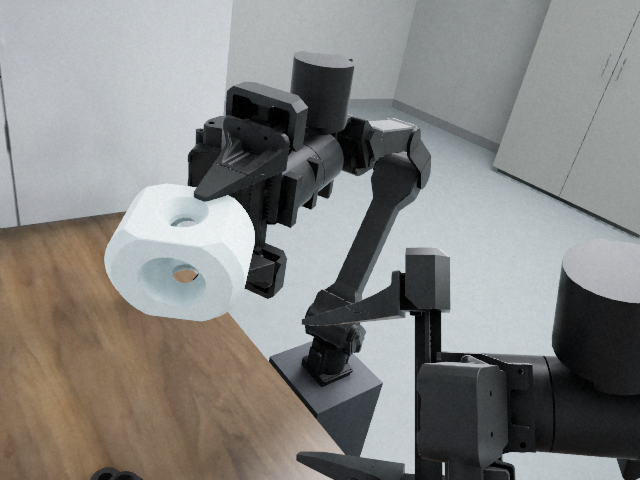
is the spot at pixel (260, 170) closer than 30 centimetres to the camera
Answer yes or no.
No
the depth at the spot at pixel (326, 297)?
Estimated at 76.3 centimetres.
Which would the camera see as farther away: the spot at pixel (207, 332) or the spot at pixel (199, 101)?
The spot at pixel (199, 101), it's more distant.
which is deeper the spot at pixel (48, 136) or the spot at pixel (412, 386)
My answer is the spot at pixel (412, 386).
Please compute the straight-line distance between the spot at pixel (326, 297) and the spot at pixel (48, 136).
I'd say 55.9 centimetres.
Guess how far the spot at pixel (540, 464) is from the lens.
Looks like 158.4 centimetres.
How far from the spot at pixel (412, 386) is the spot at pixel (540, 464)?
45.8 centimetres or so.
